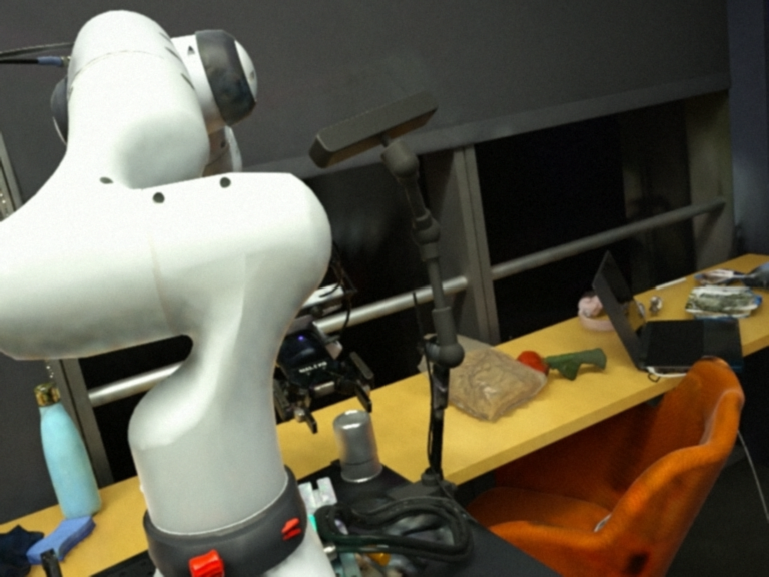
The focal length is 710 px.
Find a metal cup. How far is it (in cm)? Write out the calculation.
Position in the image: (348, 431)
Edges: (350, 410), (364, 481)
Span in the image = sqrt((364 - 350)^2 + (481 - 410)^2) = 72 px
Physical span: about 9.7 cm
Depth = focal length * physical span / span in the image = 710 * 9.7 / 72 = 95.7 cm
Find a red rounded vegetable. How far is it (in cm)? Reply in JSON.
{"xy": [529, 358], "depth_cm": 153.3}
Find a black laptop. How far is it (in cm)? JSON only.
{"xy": [668, 345], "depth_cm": 161.5}
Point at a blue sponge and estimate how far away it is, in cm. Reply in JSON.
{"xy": [69, 527], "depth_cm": 126.4}
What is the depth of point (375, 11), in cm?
160.0
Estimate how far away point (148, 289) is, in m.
0.474
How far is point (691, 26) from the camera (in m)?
2.041
